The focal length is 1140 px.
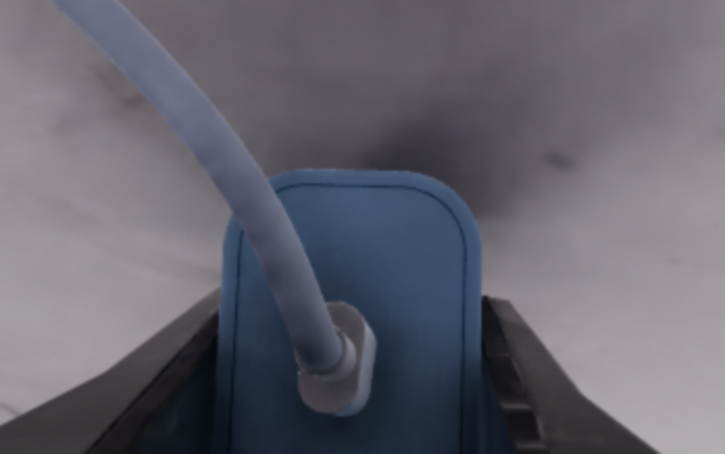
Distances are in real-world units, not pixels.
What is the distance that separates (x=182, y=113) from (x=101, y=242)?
0.092 m

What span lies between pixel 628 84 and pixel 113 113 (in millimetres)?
64

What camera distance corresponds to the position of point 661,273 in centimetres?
16.6

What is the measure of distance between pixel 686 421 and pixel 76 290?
10.8cm

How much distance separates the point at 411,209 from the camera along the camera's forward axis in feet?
0.402

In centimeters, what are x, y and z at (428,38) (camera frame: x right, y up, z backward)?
(0.8, 2.2, -13.2)

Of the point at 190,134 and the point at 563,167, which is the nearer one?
the point at 190,134

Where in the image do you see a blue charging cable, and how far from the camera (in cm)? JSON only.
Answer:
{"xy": [307, 330], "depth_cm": 8.7}

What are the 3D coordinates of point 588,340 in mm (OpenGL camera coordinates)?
(36, -18, -183)

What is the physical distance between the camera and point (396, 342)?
12.0 cm

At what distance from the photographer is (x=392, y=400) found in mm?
119

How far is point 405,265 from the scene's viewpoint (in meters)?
0.121

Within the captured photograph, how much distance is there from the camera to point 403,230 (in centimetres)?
12.2

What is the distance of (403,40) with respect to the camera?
13.3 cm

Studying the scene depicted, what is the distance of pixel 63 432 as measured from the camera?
9.3 centimetres

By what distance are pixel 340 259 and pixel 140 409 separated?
0.031 m
